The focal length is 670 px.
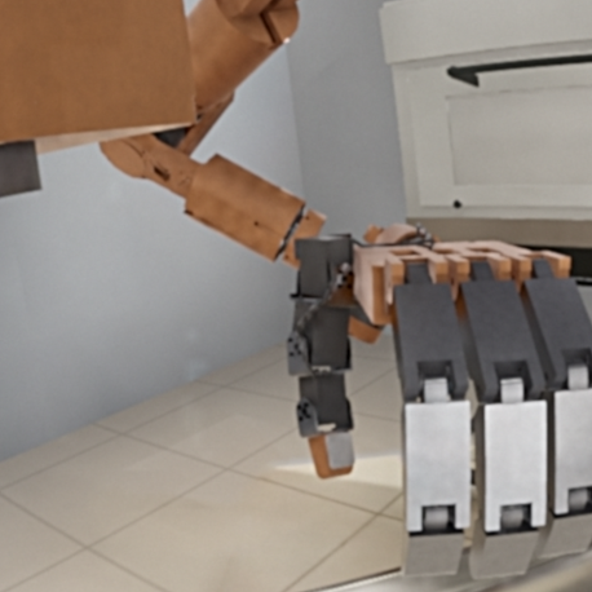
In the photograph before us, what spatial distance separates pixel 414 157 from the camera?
171.3 centimetres

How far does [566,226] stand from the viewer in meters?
1.487

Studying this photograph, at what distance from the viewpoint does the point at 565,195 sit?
4.818ft

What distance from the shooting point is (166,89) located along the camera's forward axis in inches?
8.68

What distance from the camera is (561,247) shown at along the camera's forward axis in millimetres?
1514

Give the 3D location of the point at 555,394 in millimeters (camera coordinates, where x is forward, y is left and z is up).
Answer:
(317, -130, -48)

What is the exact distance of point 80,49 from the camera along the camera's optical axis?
0.609 ft

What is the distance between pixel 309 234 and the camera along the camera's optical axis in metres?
0.654

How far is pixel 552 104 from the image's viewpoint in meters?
1.440

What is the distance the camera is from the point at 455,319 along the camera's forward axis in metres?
0.339
